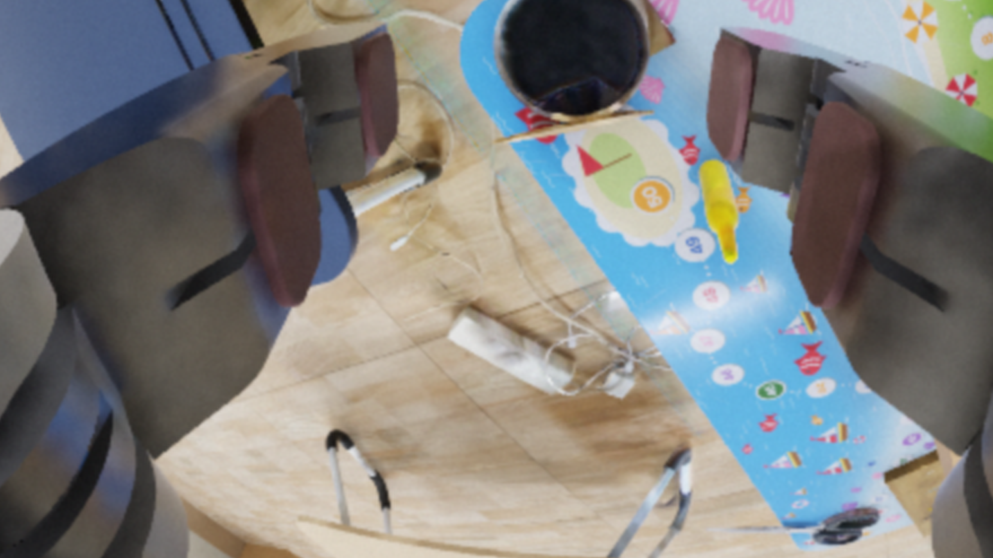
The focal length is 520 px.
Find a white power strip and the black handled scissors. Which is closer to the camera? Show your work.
White power strip: at (472, 328), depth ≈ 69.8 cm
Black handled scissors: at (838, 525), depth ≈ 40.6 cm
Comparison: 40.6 < 69.8
Answer: black handled scissors
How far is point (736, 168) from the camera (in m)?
0.123
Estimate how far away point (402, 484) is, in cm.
111.1
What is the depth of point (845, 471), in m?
0.359
